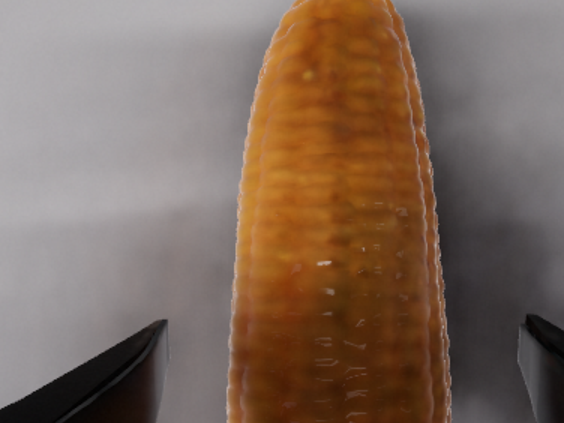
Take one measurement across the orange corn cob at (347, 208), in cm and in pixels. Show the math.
True size ~ 4.2 cm
Edges: (238, 208), (434, 208)
Apparent size = 434 - 238 = 196 px
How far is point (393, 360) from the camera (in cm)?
11.6
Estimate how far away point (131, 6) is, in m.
0.17
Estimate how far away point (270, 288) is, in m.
0.12
